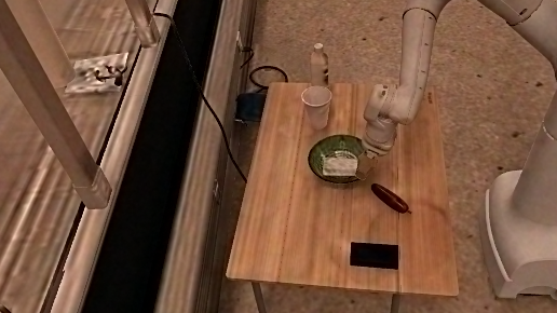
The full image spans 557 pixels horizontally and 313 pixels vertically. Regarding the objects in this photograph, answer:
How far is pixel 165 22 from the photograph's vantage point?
4.895 ft

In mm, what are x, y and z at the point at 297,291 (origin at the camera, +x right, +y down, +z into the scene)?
(68, 484, 1781)

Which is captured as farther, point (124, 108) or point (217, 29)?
point (217, 29)

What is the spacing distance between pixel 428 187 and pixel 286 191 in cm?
42.2

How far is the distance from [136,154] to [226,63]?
29.95 inches

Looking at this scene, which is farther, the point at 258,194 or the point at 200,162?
the point at 200,162

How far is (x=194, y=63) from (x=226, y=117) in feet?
1.056

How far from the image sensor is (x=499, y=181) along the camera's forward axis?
67.02 inches

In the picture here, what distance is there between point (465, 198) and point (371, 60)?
94.9cm

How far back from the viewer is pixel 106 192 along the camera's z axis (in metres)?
1.057

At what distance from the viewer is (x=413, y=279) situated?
128.4 centimetres

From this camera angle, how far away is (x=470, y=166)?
207.2 cm

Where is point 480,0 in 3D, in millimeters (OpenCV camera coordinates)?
(506, -390, 1230)

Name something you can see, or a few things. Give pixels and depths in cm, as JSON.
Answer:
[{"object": "cup", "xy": [318, 100], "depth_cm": 166.4}, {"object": "dark blue eraser", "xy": [368, 259], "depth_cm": 130.3}, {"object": "white sponge", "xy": [348, 166], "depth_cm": 149.6}, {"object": "bottle", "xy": [318, 65], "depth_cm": 166.3}]

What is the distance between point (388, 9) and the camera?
2898 millimetres

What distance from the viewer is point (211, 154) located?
166.7 cm

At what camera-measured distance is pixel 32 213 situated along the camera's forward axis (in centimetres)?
107.0

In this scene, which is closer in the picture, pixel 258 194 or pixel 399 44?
pixel 258 194
